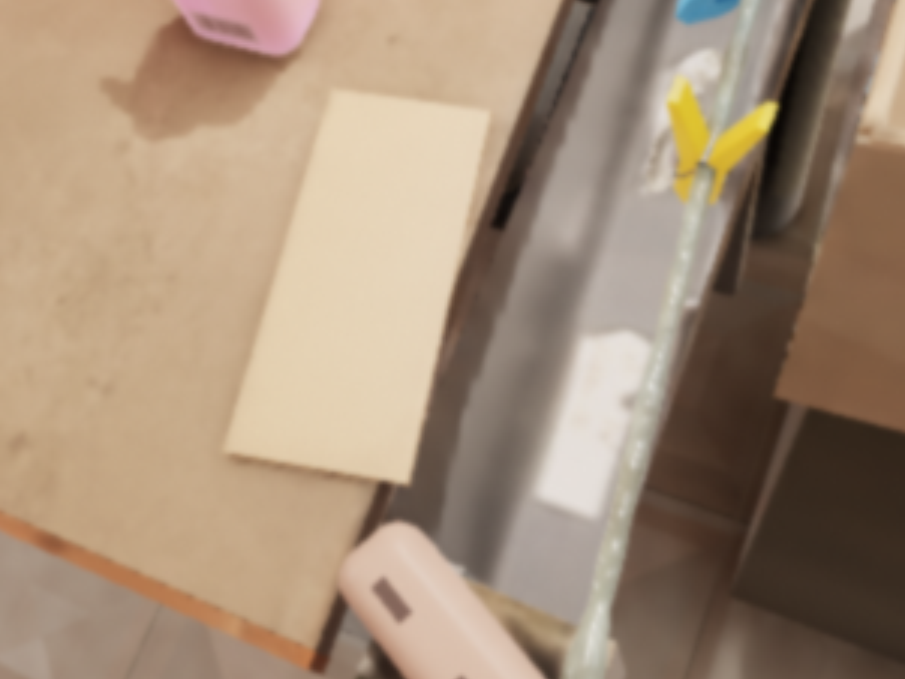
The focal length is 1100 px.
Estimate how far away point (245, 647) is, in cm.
129.0
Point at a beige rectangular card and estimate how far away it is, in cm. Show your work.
Pixel: (377, 247)
Opposite edges: (315, 469), (398, 99)
Size in the image = √((398 - 315)² + (469 - 99)²) = 379 px
True size ≈ 14.6 cm
Distance = focal length · true size / size in the image = 1100 · 14.6 / 379 = 42.4 cm
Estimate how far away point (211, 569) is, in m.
0.377
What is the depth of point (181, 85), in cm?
46.4
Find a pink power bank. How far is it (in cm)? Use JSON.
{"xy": [416, 611], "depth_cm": 30.7}
